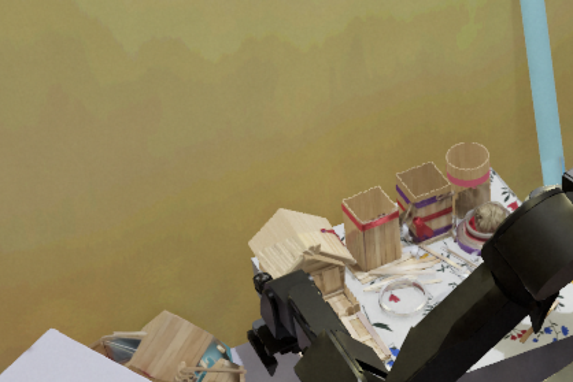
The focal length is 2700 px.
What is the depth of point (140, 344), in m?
4.407
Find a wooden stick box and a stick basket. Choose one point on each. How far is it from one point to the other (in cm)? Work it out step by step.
Wooden stick box: pixel (359, 212), depth ~ 443.0 cm
Stick basket: pixel (429, 196), depth ~ 442.0 cm
Offset across the image ~ 11.8 cm
Depth offset = 443.0 - 442.0 = 1.0 cm
Total distance = sqrt(offset across the image**2 + depth offset**2) = sqrt(11.8**2 + 1.0**2) = 11.8 cm
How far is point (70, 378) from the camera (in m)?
4.179
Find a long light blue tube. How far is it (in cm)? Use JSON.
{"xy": [547, 149], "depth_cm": 447.9}
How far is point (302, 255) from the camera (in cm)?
428.3
